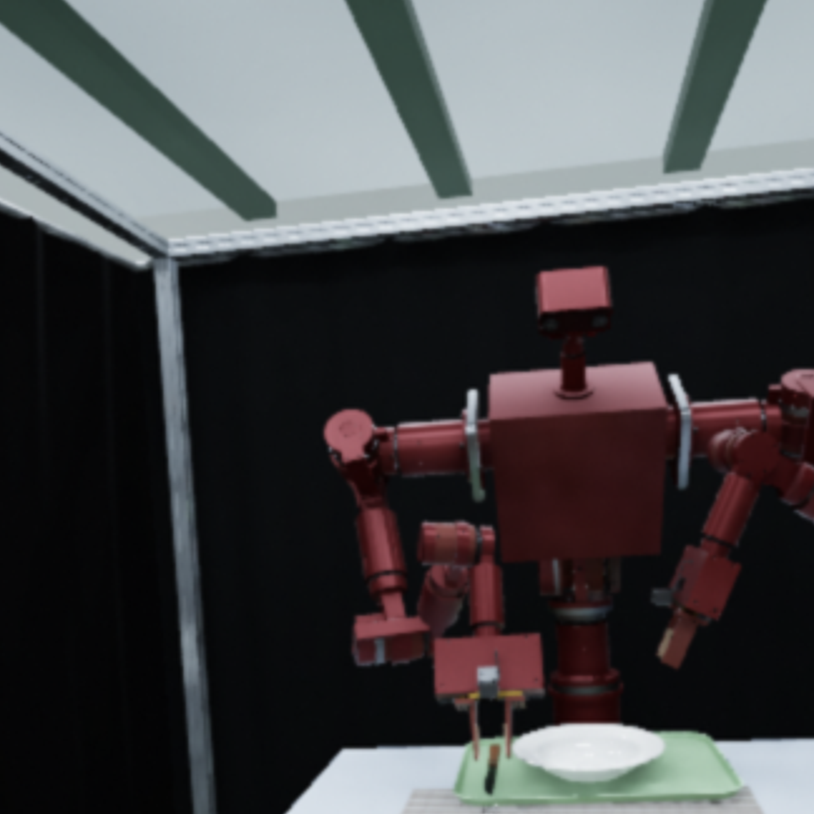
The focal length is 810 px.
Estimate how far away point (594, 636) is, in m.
1.546
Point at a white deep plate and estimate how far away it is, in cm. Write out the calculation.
Pixel: (571, 752)
Opposite edges: (512, 752), (662, 752)
Apparent span = 662 − 512 = 150 px
Physical span ≈ 20.6 cm
Distance = focal length × physical span / apparent span = 810 × 20.6 / 150 = 111.2 cm
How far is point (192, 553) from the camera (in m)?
2.334
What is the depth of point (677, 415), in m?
1.348
